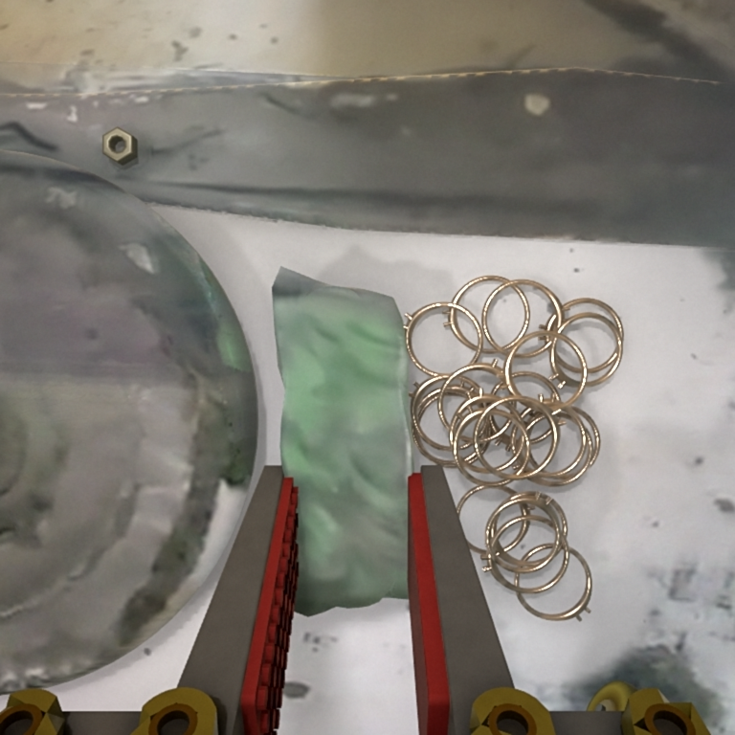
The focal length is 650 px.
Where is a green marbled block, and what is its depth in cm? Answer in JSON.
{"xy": [336, 373], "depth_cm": 14.0}
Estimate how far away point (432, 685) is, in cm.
9.3
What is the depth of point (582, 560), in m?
0.163
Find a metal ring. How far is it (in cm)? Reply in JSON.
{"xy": [457, 432], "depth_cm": 15.0}
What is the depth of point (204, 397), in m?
0.146
